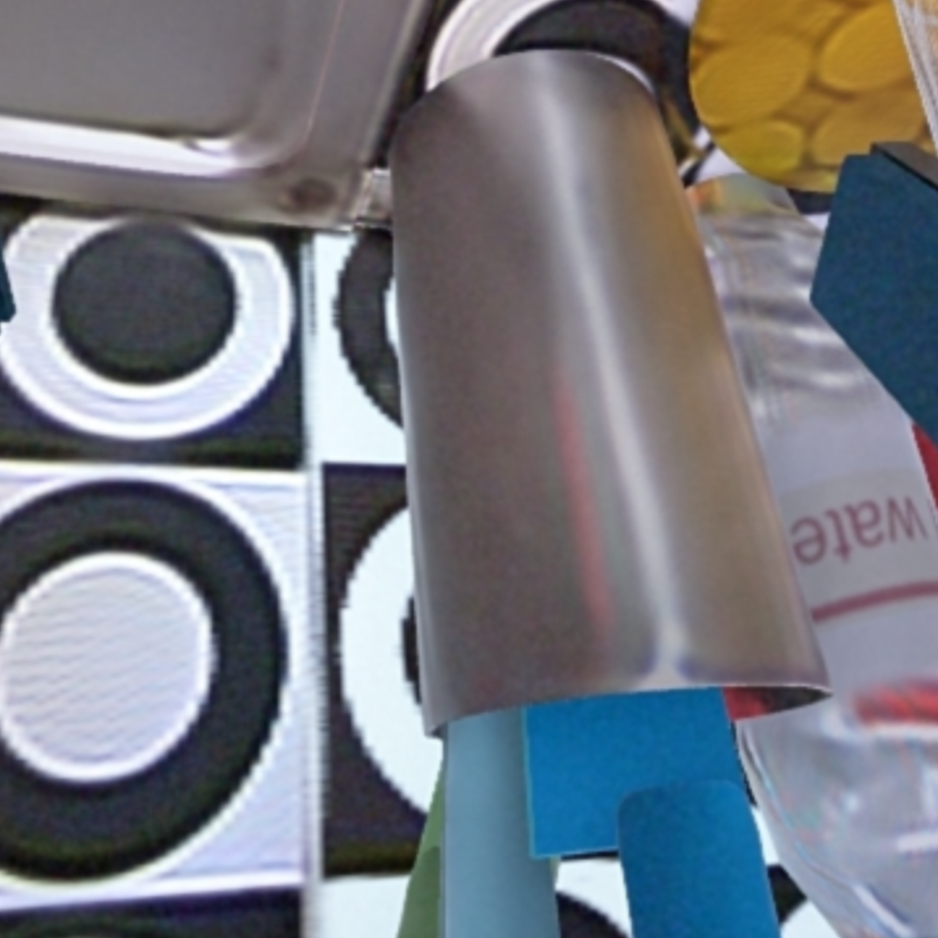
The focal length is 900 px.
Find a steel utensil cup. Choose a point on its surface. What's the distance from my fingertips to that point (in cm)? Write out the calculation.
Where the fingertips would meet: pixel (411, 230), depth ≈ 8.7 cm
Steel utensil cup: pixel (543, 276), depth ≈ 20.2 cm
Forward = object depth - fingertip depth = 20.2 - 8.7 = 11.5 cm
Right of the fingertips ≈ 3.0 cm
Down from the fingertips ≈ -0.4 cm
Distance = √(forward² + right² + down²) = √(11.5² + 3.0² + (-0.4)²) = 11.9 cm
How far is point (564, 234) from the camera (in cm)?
20.7
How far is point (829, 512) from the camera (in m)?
0.223
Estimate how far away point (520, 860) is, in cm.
15.7
